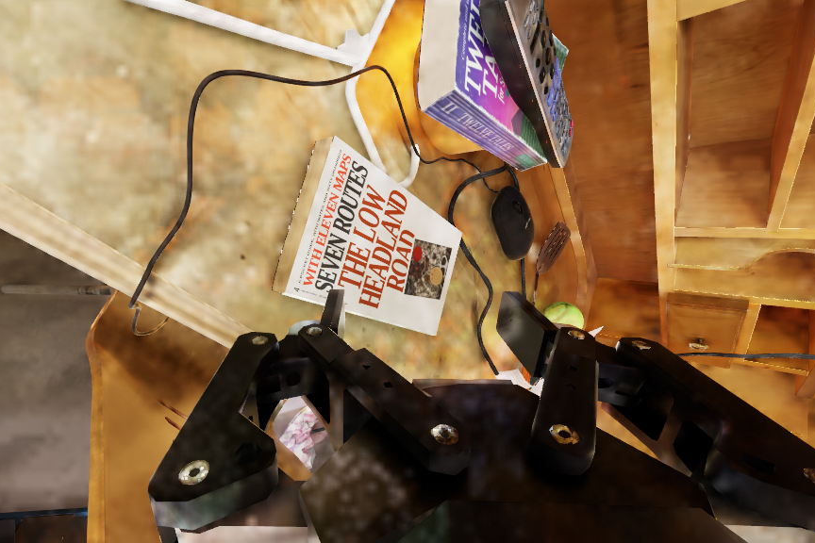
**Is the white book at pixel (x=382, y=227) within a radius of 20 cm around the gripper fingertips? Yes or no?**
yes

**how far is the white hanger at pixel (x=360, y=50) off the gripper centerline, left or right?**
left 2.7 cm

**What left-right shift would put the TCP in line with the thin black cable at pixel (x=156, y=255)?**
left 13.0 cm

